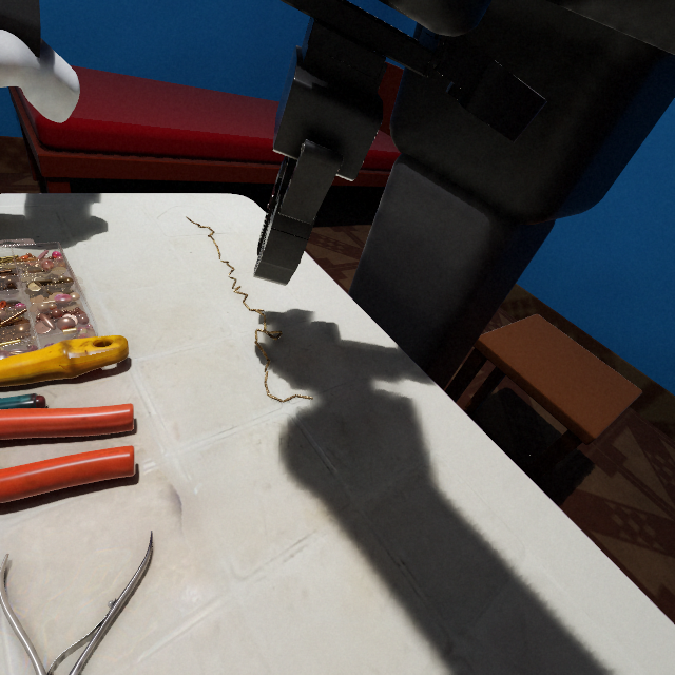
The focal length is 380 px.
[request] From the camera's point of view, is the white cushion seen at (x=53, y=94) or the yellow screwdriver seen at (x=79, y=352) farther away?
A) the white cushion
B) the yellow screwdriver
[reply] A)
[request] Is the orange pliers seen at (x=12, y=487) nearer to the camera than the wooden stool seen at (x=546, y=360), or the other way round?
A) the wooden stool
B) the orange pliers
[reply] B)
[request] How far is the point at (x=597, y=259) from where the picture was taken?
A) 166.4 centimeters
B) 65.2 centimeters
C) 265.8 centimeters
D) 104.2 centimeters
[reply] A)
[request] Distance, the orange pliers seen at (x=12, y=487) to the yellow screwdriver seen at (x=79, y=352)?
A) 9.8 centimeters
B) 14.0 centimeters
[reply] A)
